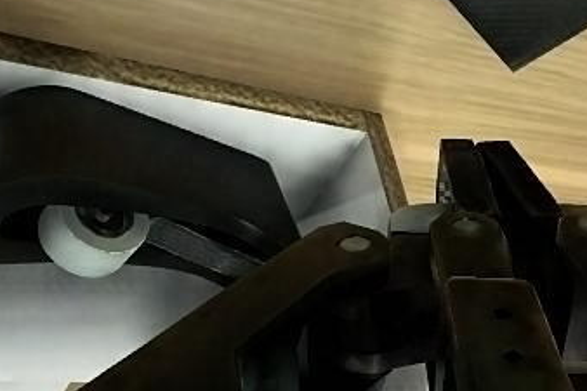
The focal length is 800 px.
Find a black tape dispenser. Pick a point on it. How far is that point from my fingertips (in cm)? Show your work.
Where the fingertips would meet: at (471, 181), depth ≈ 17.3 cm
Black tape dispenser: at (92, 159), depth ≈ 30.7 cm
Forward = object depth - fingertip depth = 30.7 - 17.3 = 13.4 cm
Right of the fingertips ≈ -12.5 cm
Down from the fingertips ≈ -0.4 cm
Total distance = √(forward² + right² + down²) = √(13.4² + (-12.5)² + (-0.4)²) = 18.3 cm
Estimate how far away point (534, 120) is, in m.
0.44
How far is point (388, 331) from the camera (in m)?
0.12
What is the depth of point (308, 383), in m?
0.12
